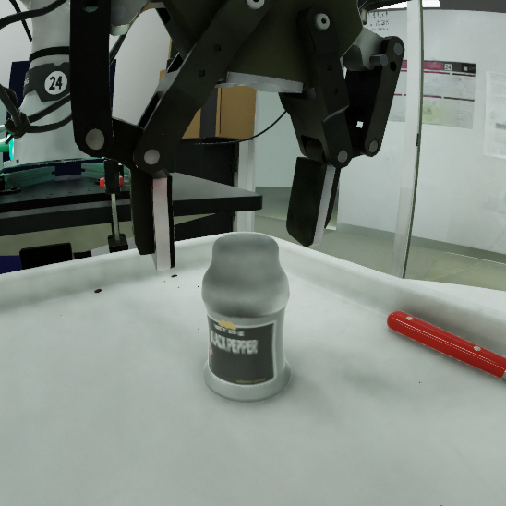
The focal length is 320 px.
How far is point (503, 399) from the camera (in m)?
0.128
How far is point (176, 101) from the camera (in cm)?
8.6
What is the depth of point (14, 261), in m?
1.255
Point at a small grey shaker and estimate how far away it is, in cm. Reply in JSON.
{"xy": [246, 360], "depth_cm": 13.0}
